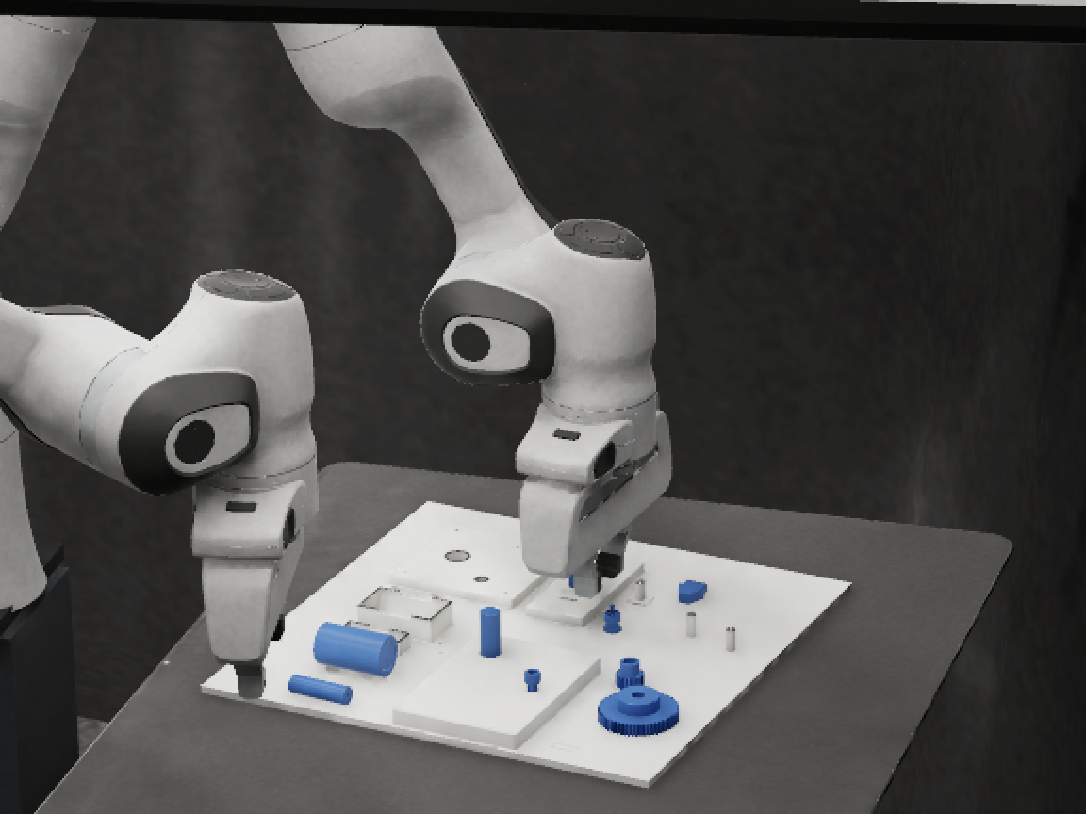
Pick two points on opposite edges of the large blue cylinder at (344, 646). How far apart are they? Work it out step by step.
True size ≈ 6.4 cm
Edge pixels: (314, 640), (395, 658)
Size in the image = √((395 - 314)² + (658 - 640)²) = 83 px
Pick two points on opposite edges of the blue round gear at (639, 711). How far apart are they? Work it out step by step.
True size ≈ 6.2 cm
Edge pixels: (597, 711), (678, 711)
Size in the image = 678 - 597 = 81 px
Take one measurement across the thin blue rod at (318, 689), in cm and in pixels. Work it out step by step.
True size ≈ 5.2 cm
Edge pixels: (288, 682), (352, 697)
Size in the image = √((352 - 288)² + (697 - 682)²) = 66 px
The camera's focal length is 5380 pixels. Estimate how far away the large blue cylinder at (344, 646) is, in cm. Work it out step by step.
Depth = focal length × true size / size in the image = 5380 × 6.4 / 83 = 414.8 cm
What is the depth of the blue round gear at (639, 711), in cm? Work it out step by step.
Depth = focal length × true size / size in the image = 5380 × 6.2 / 81 = 411.8 cm
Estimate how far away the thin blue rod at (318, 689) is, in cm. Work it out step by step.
Depth = focal length × true size / size in the image = 5380 × 5.2 / 66 = 423.9 cm
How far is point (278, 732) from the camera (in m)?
4.116
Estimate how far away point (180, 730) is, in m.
4.122
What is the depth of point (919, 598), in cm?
431.4
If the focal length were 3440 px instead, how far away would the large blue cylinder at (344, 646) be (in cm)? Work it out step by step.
Depth = focal length × true size / size in the image = 3440 × 6.4 / 83 = 265.3 cm
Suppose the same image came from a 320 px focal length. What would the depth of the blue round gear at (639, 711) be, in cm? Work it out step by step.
Depth = focal length × true size / size in the image = 320 × 6.2 / 81 = 24.5 cm
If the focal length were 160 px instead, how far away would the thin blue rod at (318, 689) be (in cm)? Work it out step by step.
Depth = focal length × true size / size in the image = 160 × 5.2 / 66 = 12.6 cm
